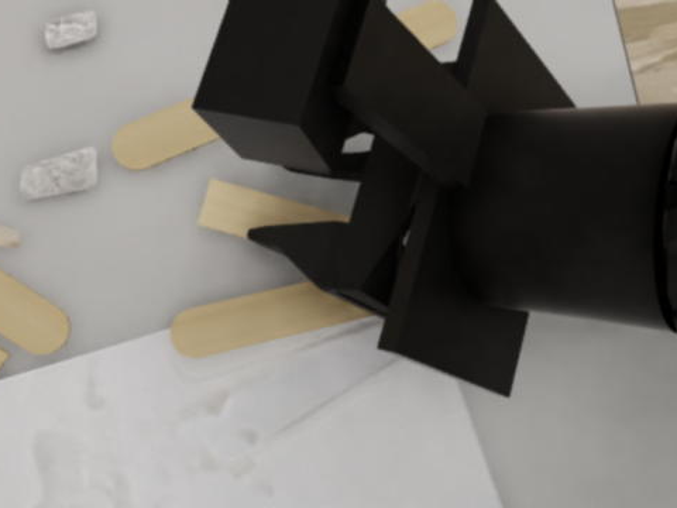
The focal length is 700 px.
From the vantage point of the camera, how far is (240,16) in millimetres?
134

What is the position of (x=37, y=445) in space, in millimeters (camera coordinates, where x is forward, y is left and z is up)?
(258, 109, -69)

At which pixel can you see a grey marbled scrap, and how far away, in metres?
(66, 171), 0.269 metres

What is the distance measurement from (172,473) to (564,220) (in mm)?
177

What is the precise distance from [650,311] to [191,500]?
0.18m

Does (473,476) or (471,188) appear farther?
(473,476)

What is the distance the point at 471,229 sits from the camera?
18.0 centimetres

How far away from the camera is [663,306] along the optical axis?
0.517ft

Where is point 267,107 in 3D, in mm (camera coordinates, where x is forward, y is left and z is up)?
(127, 13, 26)

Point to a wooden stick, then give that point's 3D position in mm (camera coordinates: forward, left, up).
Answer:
[189,127], at (277, 59, 50)

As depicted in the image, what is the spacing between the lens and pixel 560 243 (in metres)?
0.16

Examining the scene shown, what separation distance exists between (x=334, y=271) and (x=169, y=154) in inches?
4.44

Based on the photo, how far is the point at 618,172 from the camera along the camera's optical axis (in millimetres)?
155

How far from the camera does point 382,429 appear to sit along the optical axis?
272 millimetres

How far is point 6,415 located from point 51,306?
0.04 meters

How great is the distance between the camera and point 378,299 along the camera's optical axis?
195mm

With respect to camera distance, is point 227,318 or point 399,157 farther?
point 227,318

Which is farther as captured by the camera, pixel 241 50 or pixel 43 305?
pixel 43 305

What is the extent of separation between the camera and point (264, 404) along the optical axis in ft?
0.88
